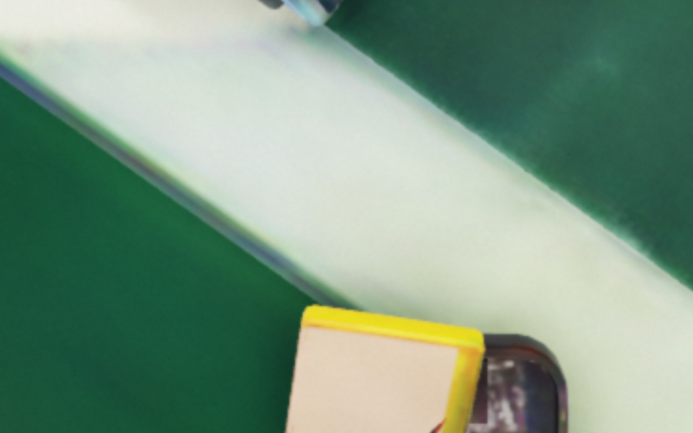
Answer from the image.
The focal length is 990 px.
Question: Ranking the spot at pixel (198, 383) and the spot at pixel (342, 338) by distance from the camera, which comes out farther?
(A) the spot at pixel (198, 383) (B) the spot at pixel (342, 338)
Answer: A

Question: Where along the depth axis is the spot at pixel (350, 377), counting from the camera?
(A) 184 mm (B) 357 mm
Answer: A

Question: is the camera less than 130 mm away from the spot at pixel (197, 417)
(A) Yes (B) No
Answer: B

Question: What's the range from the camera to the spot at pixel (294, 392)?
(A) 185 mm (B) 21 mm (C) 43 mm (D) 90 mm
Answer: A

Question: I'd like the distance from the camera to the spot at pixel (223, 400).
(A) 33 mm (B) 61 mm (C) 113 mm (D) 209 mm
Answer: D

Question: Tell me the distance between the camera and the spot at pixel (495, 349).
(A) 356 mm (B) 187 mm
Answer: B

